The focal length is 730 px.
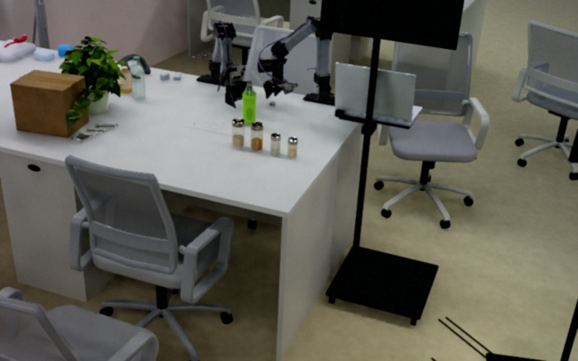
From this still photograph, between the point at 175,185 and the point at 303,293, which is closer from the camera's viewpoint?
the point at 175,185

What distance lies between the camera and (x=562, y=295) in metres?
3.637

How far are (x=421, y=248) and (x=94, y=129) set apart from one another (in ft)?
6.026

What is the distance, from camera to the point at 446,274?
375.8cm

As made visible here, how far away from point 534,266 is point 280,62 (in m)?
1.724

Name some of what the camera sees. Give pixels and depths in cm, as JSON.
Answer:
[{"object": "water bottle", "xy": [139, 81], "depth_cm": 365.0}, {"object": "glass seasoning jar", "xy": [240, 136], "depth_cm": 322.6}, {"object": "flat white strip", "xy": [209, 128], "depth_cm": 342.8}, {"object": "green drink bottle", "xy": [250, 108], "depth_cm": 343.0}, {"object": "potted plant", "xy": [95, 99], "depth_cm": 334.6}]

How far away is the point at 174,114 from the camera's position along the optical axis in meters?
3.557

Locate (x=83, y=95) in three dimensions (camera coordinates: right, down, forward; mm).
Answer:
(-946, -391, 3349)

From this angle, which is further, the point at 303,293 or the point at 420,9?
the point at 303,293

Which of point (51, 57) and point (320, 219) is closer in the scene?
point (320, 219)

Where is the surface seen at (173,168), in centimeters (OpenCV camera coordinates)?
(-48.5, -4.9, 304.8)

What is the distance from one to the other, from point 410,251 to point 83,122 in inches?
72.05

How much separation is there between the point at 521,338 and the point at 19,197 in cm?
237.6

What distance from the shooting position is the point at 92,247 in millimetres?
2891

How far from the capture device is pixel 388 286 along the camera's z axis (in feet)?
11.539

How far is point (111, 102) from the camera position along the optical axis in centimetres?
365.9

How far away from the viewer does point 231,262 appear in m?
3.768

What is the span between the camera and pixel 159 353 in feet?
10.310
